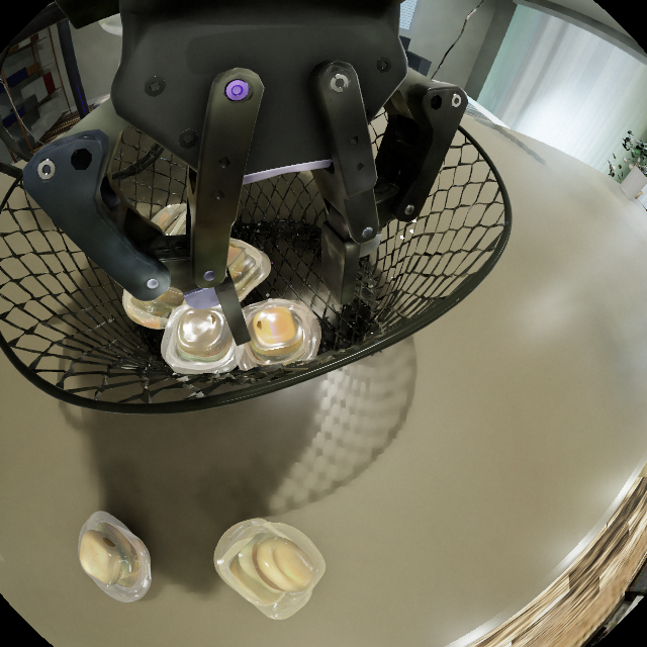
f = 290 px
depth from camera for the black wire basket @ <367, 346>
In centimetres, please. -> ~5.0 centimetres
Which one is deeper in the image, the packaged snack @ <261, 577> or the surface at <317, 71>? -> the packaged snack @ <261, 577>
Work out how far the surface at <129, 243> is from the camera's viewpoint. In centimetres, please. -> ~6.7 centimetres
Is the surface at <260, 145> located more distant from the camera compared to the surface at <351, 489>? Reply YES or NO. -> NO
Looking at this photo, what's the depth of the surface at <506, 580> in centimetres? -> ~10.5 centimetres
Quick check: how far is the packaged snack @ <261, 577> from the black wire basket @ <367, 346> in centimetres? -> ~9.8 centimetres
